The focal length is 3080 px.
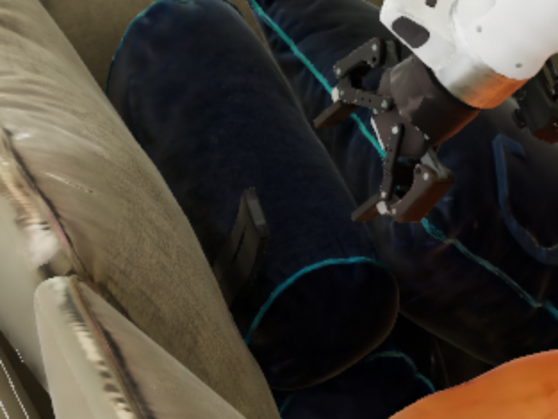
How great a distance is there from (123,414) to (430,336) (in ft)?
2.147

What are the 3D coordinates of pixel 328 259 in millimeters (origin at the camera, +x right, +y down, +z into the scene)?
(44, 44, 2728)

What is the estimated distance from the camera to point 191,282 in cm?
263.4

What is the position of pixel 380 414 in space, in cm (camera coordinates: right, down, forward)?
(9.3, 18.8, 282.7)

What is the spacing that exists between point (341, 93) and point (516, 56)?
0.688 ft

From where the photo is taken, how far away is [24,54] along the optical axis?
9.188 ft

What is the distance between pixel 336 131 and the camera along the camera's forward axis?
282.7cm

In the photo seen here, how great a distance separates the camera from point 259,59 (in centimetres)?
289.4

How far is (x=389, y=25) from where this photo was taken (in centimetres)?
247.9

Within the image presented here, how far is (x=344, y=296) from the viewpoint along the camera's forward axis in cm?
272.9

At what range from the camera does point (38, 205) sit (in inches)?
99.22

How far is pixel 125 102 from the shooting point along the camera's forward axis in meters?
2.932

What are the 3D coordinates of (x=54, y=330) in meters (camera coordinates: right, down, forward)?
(-0.174, 0.094, 2.395)

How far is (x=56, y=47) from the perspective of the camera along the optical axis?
2.878 meters
